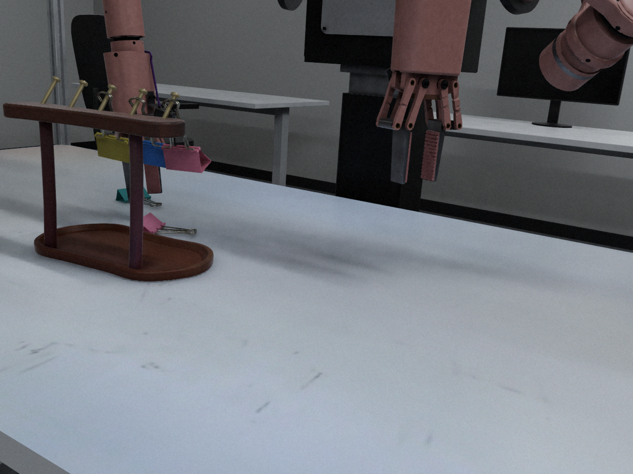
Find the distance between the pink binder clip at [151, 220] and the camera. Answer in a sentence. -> The camera's distance to the pink binder clip at [151, 220] comes out to 85.6 cm.
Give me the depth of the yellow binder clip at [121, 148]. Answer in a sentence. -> The yellow binder clip at [121, 148] appears at a camera distance of 70.7 cm.
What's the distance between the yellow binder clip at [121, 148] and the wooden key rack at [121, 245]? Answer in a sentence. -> The distance separating the yellow binder clip at [121, 148] and the wooden key rack at [121, 245] is roughly 13.2 cm.
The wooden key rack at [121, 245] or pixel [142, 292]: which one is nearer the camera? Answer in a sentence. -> Weighing the wooden key rack at [121, 245] against pixel [142, 292] for camera distance, the nearer is pixel [142, 292].
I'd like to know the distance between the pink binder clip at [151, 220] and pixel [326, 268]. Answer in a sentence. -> As the crow flies, the pink binder clip at [151, 220] to pixel [326, 268] is 27.6 cm.
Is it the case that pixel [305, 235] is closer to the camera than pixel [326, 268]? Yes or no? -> No
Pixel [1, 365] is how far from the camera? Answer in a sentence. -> Pixel [1, 365] lies at roughly 47.5 cm from the camera.
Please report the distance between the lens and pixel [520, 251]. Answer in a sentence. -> From the viewpoint of this photo, pixel [520, 251] is 87.5 cm away.
